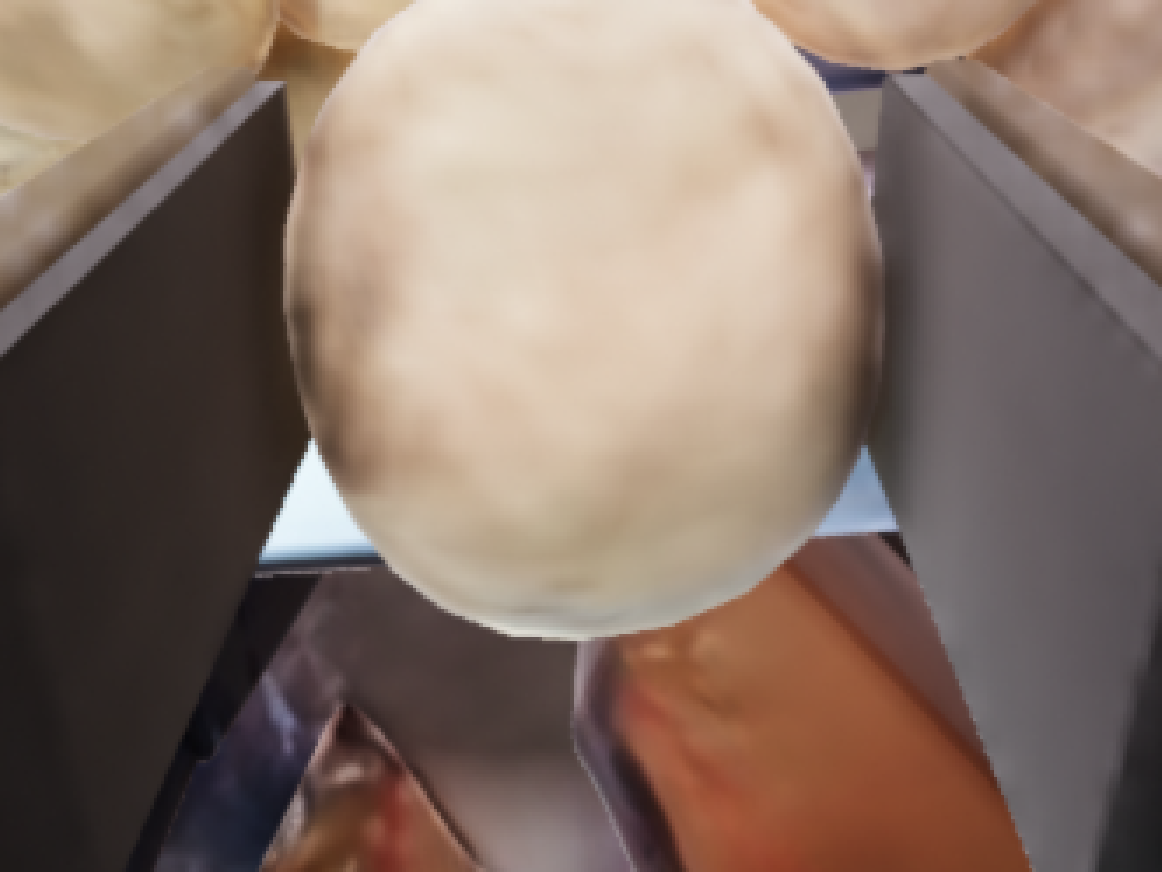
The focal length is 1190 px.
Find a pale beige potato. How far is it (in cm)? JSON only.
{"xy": [670, 341], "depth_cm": 7.4}
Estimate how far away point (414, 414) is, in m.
0.077
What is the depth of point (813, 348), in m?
0.077
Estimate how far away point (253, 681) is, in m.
0.816
